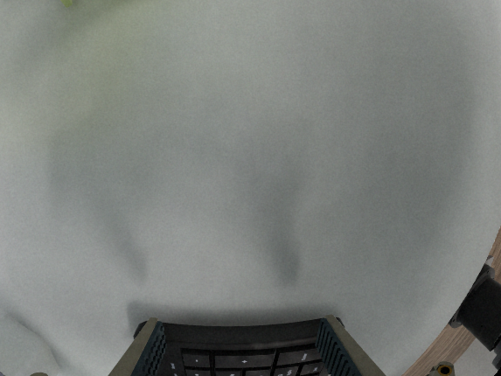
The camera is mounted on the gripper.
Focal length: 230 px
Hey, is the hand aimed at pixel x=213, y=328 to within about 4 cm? yes
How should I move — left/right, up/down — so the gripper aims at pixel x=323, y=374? Move 6.4 cm right and 7.4 cm down.
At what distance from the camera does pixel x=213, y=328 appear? I'd say 11.8 cm.
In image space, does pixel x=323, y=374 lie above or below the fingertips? Pixel x=323, y=374 appears below the fingertips in the image.
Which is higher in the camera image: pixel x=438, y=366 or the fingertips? In the camera image, the fingertips appear higher than pixel x=438, y=366.
